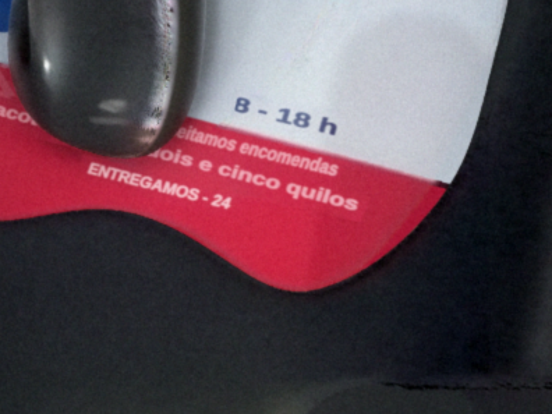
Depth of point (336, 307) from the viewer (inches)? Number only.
41.2
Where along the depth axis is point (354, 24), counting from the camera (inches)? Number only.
41.7
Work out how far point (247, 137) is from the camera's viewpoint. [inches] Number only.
41.4
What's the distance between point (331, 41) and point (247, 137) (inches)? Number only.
1.6
